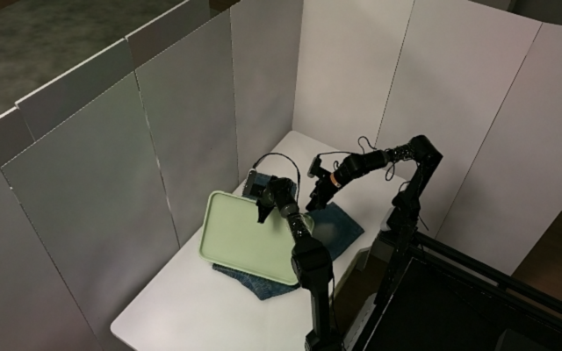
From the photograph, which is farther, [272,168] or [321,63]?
[272,168]

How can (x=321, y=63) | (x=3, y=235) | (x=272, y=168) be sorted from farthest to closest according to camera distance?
(x=272, y=168), (x=321, y=63), (x=3, y=235)

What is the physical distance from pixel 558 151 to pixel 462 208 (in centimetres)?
47.3

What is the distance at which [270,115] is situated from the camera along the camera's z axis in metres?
2.00

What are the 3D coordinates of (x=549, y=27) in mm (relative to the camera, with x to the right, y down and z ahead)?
(826, -456, 1457)

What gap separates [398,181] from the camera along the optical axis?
2.07 m

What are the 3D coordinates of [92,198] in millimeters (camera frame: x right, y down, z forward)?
(-506, 63, 1272)

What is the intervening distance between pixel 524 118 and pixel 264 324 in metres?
1.17

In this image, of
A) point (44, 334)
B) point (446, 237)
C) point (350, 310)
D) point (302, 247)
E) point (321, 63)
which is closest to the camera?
point (302, 247)

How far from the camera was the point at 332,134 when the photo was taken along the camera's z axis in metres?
2.19

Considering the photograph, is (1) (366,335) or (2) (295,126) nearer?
(1) (366,335)

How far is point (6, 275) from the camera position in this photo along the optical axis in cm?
113.3

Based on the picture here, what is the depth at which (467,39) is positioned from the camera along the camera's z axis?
1.61 meters

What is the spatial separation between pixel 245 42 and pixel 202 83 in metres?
0.23

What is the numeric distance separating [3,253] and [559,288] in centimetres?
261.4

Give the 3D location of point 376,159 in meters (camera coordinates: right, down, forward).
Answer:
(0.288, -0.049, 1.427)

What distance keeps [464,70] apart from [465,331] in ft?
2.96

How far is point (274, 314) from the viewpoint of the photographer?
5.331 ft

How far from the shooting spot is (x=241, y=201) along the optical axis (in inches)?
64.64

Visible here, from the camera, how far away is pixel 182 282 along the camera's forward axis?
1.70m

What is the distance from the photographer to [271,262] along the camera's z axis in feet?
5.45

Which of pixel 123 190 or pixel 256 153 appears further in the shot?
pixel 256 153

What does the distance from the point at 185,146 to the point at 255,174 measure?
0.25 meters
